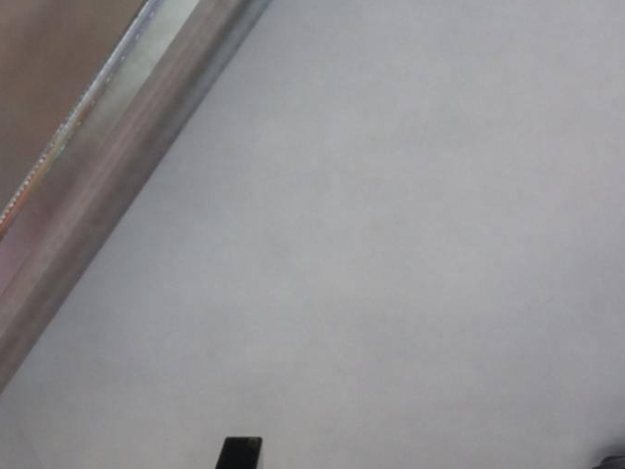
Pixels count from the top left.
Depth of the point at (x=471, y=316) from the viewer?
268 mm
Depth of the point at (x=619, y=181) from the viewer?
258 mm
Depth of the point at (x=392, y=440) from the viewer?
274 mm
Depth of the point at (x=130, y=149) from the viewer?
284 mm
